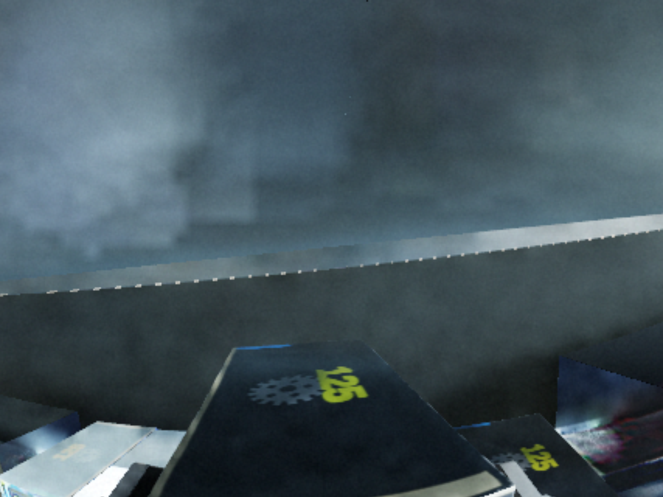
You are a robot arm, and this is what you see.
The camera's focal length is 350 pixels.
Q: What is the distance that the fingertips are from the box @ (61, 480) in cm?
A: 22.5 cm
